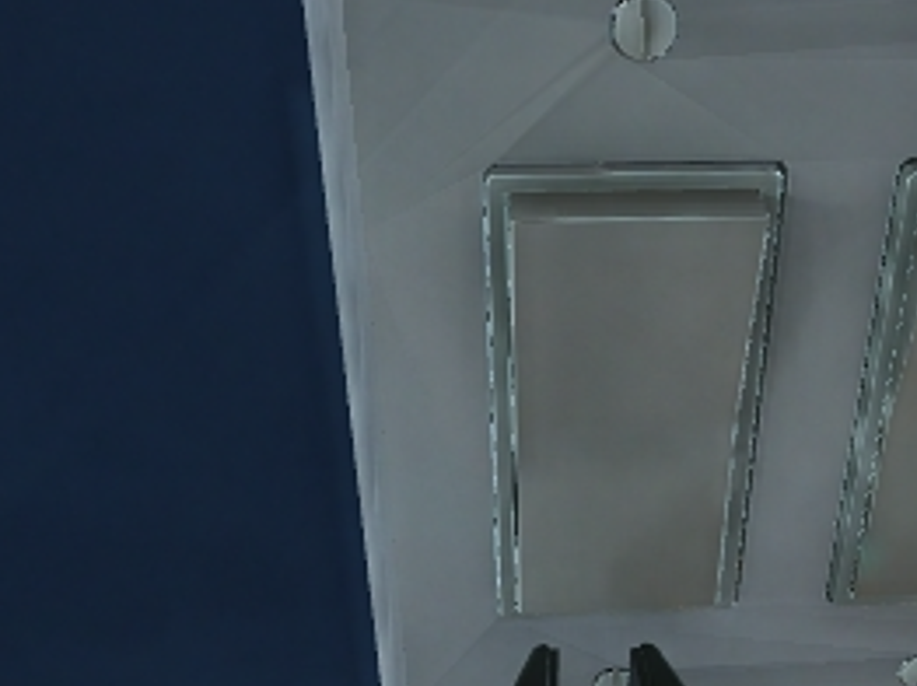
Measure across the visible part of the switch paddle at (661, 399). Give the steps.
True size ≈ 2.7 cm
Edges: (514, 403), (741, 398)
Size in the image = √((741 − 514)² + (403 − 398)²) = 227 px
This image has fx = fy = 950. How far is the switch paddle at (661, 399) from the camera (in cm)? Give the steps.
Distance from the camera = focal length × true size ÷ size in the image = 950 × 2.7 ÷ 227 = 11.3 cm
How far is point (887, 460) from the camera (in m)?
0.122
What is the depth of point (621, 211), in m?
0.100
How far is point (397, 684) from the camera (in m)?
0.138
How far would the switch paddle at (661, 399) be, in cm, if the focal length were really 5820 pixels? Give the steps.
Distance from the camera = focal length × true size ÷ size in the image = 5820 × 2.7 ÷ 227 = 69.2 cm
